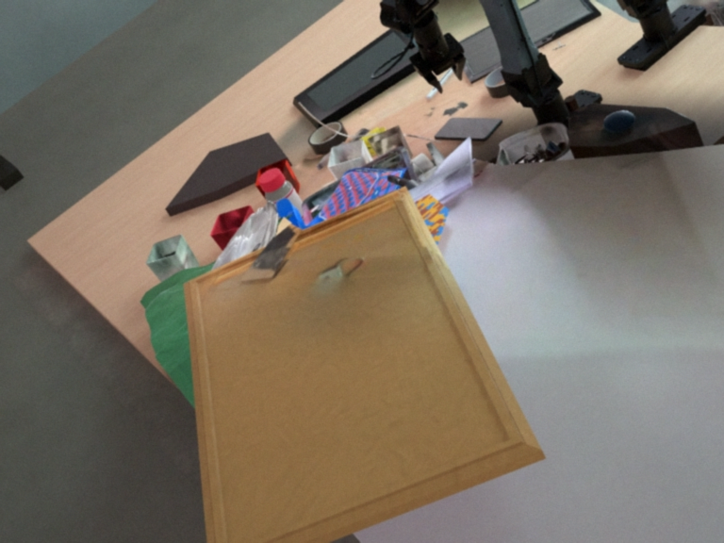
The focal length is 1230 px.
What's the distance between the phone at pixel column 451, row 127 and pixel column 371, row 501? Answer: The straight-line distance between the phone at pixel column 451, row 127 and pixel column 371, row 501 is 4.4 ft.
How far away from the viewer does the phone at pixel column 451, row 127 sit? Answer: The camera's distance to the phone at pixel column 451, row 127 comes out to 8.6 ft.
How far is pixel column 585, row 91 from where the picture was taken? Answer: Pixel column 585, row 91 is at a depth of 8.0 ft.
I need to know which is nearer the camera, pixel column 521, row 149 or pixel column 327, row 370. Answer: Between pixel column 521, row 149 and pixel column 327, row 370, the one closer to the camera is pixel column 327, row 370.
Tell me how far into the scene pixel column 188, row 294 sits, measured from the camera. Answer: The estimated depth of pixel column 188, row 294 from the camera is 6.8 ft.
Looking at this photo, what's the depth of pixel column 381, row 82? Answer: The camera is separated from pixel column 381, row 82 by 9.6 ft.
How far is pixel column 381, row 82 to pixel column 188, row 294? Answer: The straight-line distance between pixel column 381, row 82 and pixel column 188, row 294 is 3.5 ft.
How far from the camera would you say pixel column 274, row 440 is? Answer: The estimated depth of pixel column 274, row 440 from the camera is 5.3 ft.
